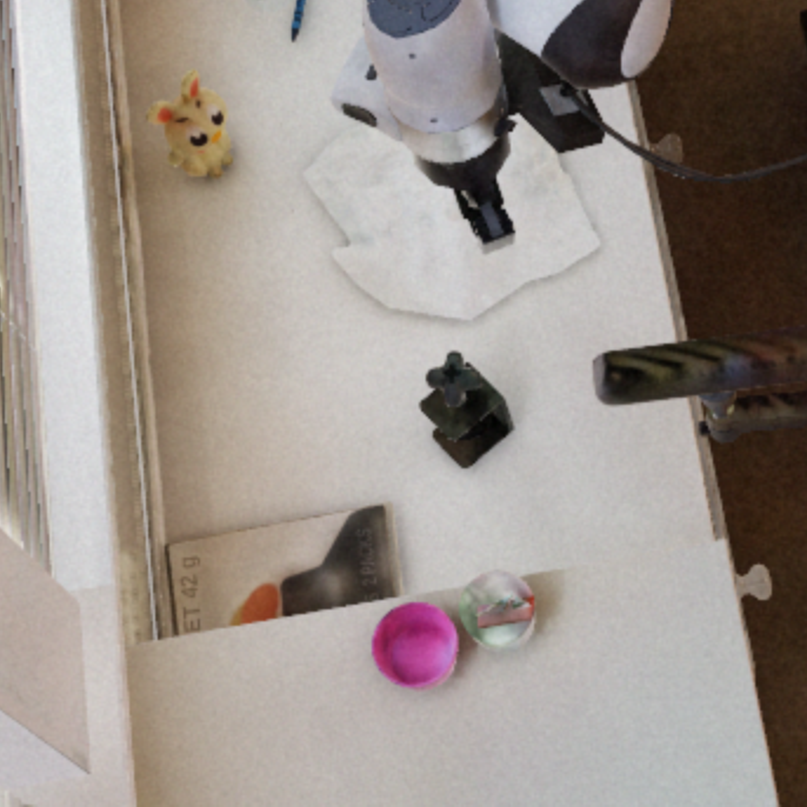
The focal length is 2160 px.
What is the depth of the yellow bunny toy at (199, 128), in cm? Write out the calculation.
Physical size ≈ 7.2 cm
Opposite edges: (167, 158), (225, 104)
Apparent size = √((225 − 167)² + (158 − 104)²) = 79 px
Distance from the camera = focal length × physical size ÷ apparent size = 2160 × 7.2 ÷ 79 = 196.9 cm
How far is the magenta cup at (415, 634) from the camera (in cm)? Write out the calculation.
Physical size ≈ 6.2 cm
Opposite edges: (415, 602), (415, 691)
Apparent size = 691 − 602 = 89 px
Distance from the camera = focal length × physical size ÷ apparent size = 2160 × 6.2 ÷ 89 = 150.5 cm
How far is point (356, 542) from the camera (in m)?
1.74
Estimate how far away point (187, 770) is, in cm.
147.5
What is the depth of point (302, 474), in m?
1.79
